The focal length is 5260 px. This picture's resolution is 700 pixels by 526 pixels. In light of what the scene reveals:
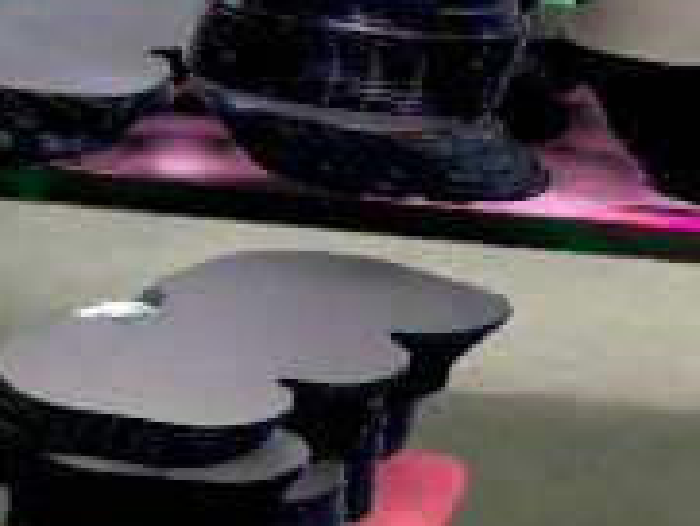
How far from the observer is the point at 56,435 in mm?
3813

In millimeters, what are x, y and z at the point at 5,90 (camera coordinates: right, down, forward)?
(-277, -138, 4240)

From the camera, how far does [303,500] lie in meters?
3.851

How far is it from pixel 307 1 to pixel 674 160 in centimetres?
32.1

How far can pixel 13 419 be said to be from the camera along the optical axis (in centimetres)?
383.3

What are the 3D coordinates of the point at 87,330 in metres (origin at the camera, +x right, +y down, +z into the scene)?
(-0.198, 0.051, 3.966)

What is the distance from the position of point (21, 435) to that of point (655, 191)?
2.201ft

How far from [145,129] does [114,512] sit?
2.120 feet

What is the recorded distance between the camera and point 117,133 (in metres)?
4.301

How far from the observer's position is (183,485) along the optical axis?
3776 mm

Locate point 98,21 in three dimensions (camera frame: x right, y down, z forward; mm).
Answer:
(-211, -203, 4425)

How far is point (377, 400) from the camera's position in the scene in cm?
393.5

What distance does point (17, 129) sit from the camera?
4.271 meters

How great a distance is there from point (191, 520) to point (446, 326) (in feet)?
0.989

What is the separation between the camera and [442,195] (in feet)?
13.827

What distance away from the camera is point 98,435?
12.478ft
